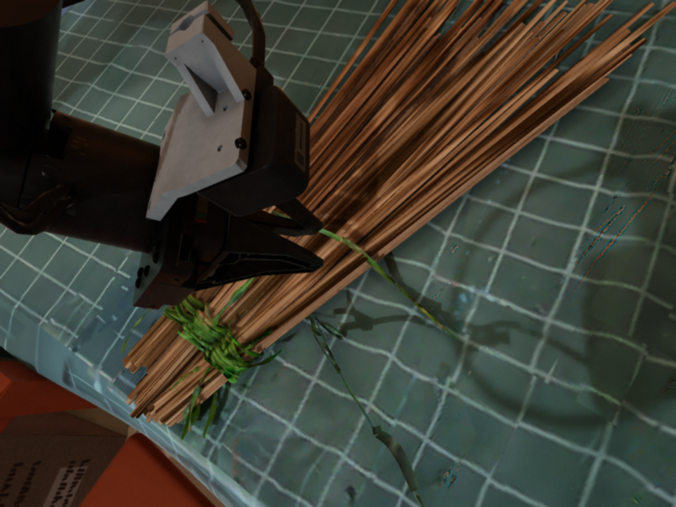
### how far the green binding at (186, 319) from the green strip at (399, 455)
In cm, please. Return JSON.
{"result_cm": 21.1}

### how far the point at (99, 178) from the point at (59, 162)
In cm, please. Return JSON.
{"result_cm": 1.6}

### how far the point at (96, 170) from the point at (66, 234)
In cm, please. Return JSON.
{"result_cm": 3.7}

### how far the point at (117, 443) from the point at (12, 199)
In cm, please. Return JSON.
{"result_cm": 103.6}

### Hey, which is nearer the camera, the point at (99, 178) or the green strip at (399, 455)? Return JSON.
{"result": "point at (99, 178)"}

